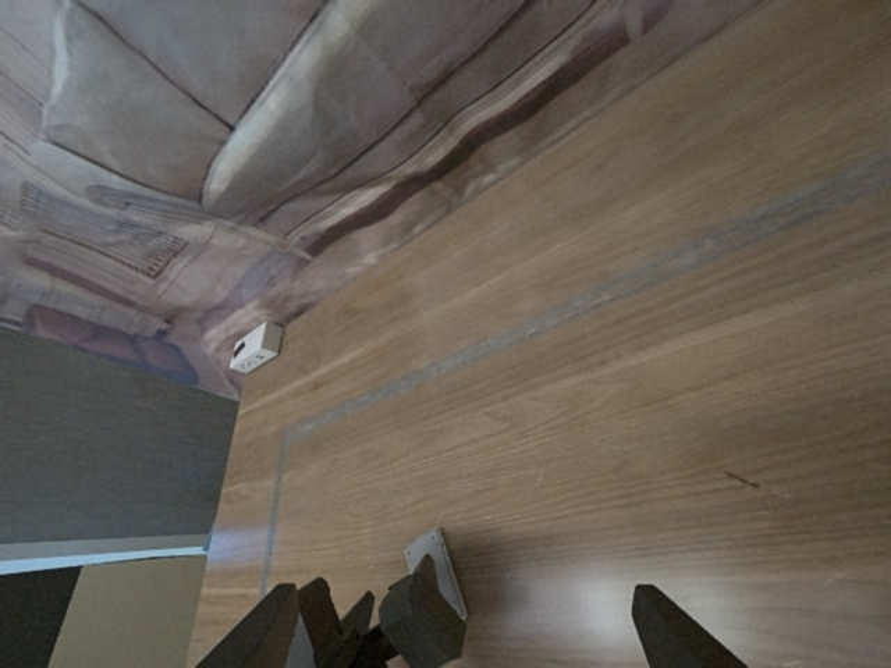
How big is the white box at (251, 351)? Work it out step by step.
Physical size ≈ 15.7 cm
Edges: (229, 368), (282, 330)
Size in pixels = √((282 − 229)² + (368 − 330)²) = 65 px
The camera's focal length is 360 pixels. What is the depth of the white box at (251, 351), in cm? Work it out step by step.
Depth = focal length × physical size / size in pixels = 360 × 15.7 / 65 = 87.0 cm
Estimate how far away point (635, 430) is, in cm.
32.5
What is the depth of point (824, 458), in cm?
24.8
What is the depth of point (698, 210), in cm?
35.9
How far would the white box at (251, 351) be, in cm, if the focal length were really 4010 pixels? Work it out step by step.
Depth = focal length × physical size / size in pixels = 4010 × 15.7 / 65 = 968.6 cm
